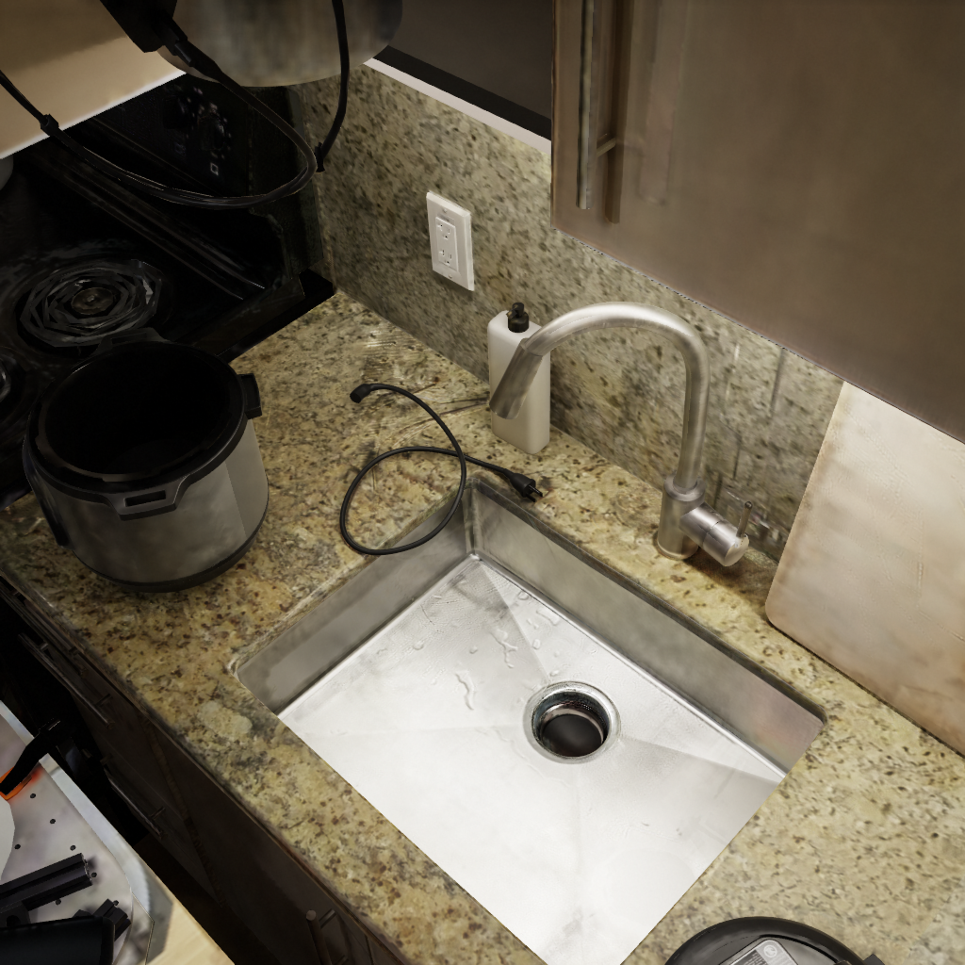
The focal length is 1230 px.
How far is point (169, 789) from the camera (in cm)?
163.0
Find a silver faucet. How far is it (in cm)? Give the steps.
Pixel: (688, 523)
Endpoints: (660, 513), (722, 520)
Apparent size = sqrt((722 - 660)**2 + (520 - 513)**2) = 62 px
Physical size ~ 7.2 cm
Depth = focal length * physical size / apparent size = 1230 * 7.2 / 62 = 142.8 cm
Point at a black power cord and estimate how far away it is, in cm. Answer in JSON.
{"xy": [518, 479], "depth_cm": 147.9}
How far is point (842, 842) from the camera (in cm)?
117.3
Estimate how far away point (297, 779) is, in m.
1.236
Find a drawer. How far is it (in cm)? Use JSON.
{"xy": [58, 647], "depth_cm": 143.9}
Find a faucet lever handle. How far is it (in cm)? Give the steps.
Pixel: (727, 544)
Endpoints: (721, 520), (748, 546)
Apparent size = sqrt((748 - 721)**2 + (546 - 520)**2) = 37 px
Physical size ~ 4.2 cm
Depth = focal length * physical size / apparent size = 1230 * 4.2 / 37 = 139.6 cm
